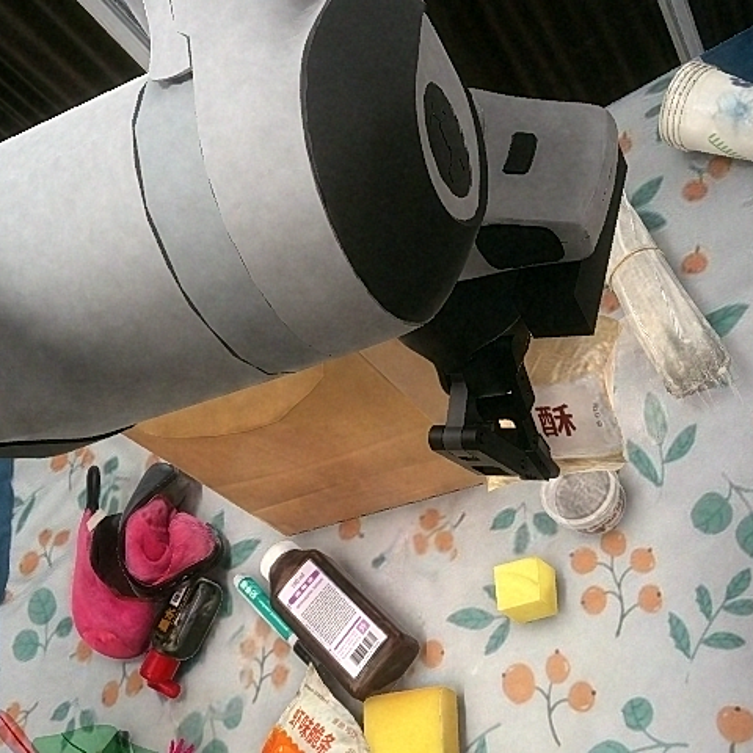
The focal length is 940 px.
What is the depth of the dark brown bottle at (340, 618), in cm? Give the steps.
Physical size ≈ 6.3 cm
Endpoints: (309, 650), (366, 593)
Apparent size = √((366 − 309)² + (650 − 593)²) = 81 px
Depth = focal length × physical size / apparent size = 940 × 6.3 / 81 = 73.1 cm
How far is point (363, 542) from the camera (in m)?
0.809
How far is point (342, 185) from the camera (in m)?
0.227
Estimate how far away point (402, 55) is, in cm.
24.3
